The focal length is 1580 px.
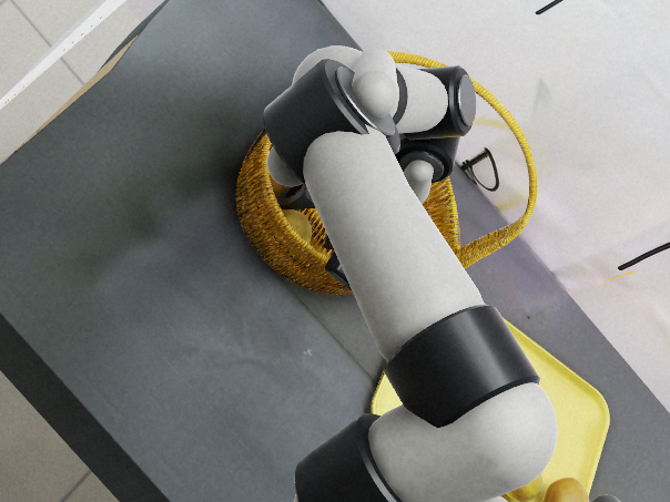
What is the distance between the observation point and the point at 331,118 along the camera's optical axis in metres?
1.12

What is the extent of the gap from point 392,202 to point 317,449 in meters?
0.18

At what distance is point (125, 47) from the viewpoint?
1.62m

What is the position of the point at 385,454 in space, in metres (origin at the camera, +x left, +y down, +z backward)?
(-0.033, 0.135, -1.044)

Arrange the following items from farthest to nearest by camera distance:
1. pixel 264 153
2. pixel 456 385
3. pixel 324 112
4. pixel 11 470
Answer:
pixel 11 470
pixel 264 153
pixel 324 112
pixel 456 385

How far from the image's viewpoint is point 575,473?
1804 mm

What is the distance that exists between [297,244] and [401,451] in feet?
1.82

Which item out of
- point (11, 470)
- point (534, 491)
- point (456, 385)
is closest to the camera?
point (456, 385)

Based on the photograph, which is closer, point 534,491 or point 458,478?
point 458,478

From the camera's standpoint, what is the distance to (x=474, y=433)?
39.84 inches

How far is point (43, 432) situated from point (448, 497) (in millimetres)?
1319

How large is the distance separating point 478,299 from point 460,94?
1.249ft

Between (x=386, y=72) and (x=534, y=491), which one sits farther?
(x=534, y=491)

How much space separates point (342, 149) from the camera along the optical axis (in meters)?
1.11

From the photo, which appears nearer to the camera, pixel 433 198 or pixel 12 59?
pixel 433 198

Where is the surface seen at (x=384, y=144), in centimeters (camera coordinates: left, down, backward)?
(-3.5, -7.6, -112.8)

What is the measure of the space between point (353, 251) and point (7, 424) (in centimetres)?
126.4

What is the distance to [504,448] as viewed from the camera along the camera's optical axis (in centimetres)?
100.9

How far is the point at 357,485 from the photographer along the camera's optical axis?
3.416ft

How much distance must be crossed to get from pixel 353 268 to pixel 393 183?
2.66 inches

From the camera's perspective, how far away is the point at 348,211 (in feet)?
3.57

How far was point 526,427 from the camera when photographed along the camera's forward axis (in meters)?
1.01

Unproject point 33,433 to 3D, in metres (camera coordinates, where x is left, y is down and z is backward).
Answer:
(0.429, 0.261, -2.246)
